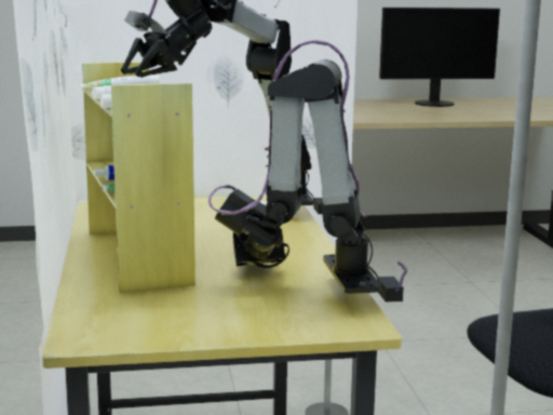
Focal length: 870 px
Which is nearer to the camera, would you say: point 522,340 or point 307,356?

point 307,356

depth of the light wooden shelf @ 153,119
Report lengths in centimeters. No need to be exact. Leave out the unit.

161

From the light wooden shelf @ 153,119, how far is point 258,178, in centimeters? No need to be exact. Leave out the unit.

84

Estimate the distance between the camera and point 200,88. Report lengths in centimeters. No need to be exact. Leave out the unit.

233

Find the real distance, not the image one, between point 224,107 and point 307,356. Report lengths in centimeters. No need to be exact. Leave out the unit.

101

